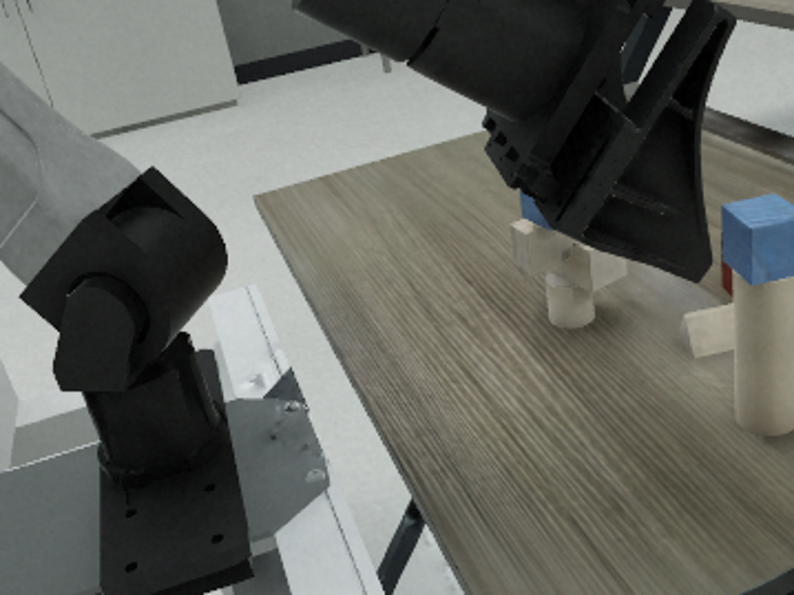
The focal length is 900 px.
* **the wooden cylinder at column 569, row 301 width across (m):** 0.027
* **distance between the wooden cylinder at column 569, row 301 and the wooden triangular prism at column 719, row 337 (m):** 0.092
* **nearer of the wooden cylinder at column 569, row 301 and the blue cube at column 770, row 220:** blue cube
